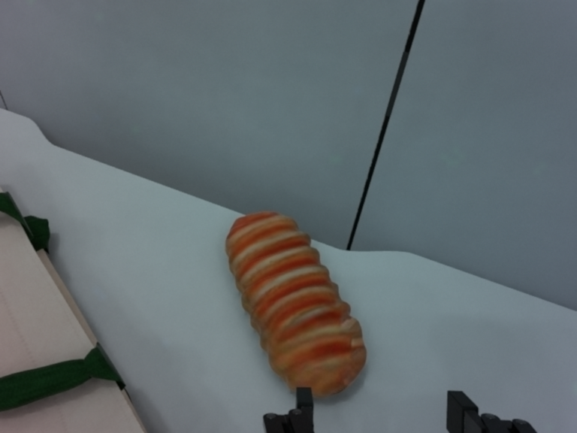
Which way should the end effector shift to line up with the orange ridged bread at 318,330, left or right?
The orange ridged bread at 318,330 lies to the gripper's left.

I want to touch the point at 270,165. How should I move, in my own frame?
In the tool frame, the point at 270,165 is offset from the fingertips by 2.2 inches to the left, 5.1 inches up and 7.3 inches forward.

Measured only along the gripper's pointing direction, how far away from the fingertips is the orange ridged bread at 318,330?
The fingertips would come level with the orange ridged bread at 318,330 after a forward move of 2.9 inches.

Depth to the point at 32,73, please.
The distance from the camera to the point at 32,73 is 16.3 inches.

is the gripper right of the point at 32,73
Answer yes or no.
Yes.

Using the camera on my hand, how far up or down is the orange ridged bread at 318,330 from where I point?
On the wrist cam picture, the orange ridged bread at 318,330 is away from where the fingers aim, vertically, by 0.5 inches up.

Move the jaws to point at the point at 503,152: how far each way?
To aim the arm at the point at 503,152, jog it 4.2 inches to the right and 5.0 inches up.

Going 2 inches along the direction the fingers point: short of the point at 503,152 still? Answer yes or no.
Yes.

